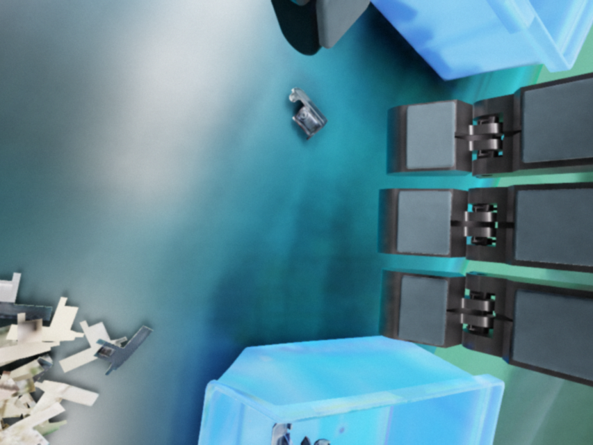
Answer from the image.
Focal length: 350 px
<question>what depth is point (33, 274) at
(in cm) Number only.</question>
<answer>13.6</answer>
<question>What depth would a depth sensor at the camera report for point (546, 142) in cm? Number only.</question>
<answer>10.6</answer>
<question>What's the z-distance of point (461, 37) from the camera in cm? Number only.</question>
<answer>17.1</answer>
